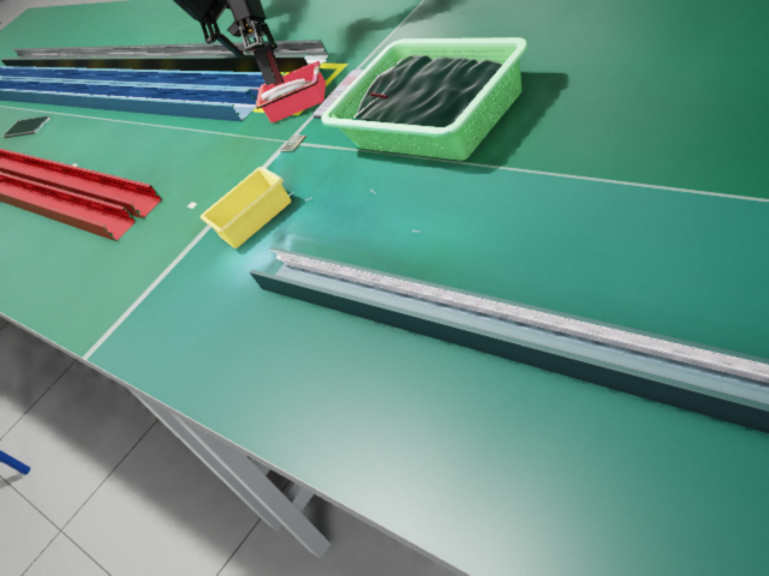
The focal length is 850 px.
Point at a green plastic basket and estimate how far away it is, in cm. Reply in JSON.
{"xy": [449, 136], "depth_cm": 138.5}
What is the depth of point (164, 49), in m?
2.41
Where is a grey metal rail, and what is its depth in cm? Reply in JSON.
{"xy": [383, 293], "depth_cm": 128.5}
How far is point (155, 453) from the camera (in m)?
2.43
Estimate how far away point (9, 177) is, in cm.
220.4
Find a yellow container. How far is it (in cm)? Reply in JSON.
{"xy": [237, 217], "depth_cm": 152.4}
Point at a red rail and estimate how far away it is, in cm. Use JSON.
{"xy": [106, 217], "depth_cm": 188.5}
